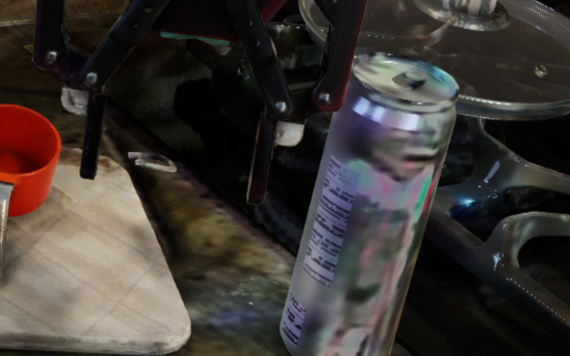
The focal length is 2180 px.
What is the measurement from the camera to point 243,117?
4.290 ft

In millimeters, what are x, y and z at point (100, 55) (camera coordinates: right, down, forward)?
(-78, -52, 929)

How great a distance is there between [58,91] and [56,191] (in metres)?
0.143

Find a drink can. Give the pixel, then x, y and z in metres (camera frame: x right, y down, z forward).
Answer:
[370,204], at (0.040, 0.012, 1.030)

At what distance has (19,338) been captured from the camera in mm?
1034

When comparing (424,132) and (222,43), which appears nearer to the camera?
(222,43)

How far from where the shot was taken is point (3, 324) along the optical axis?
104.0 cm

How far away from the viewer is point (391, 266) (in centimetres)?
104.9

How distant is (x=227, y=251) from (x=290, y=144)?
9.26 inches

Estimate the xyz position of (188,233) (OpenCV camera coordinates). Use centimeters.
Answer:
(-5.2, 3.0, 117.7)

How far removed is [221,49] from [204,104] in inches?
1.42

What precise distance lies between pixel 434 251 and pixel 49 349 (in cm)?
26.3

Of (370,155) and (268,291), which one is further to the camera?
(268,291)

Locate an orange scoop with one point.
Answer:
[1, 174]

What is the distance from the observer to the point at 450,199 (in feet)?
3.966

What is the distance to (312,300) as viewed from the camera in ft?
3.484

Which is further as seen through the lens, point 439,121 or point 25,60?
point 25,60

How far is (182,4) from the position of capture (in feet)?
3.045

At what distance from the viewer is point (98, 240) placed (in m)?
1.134
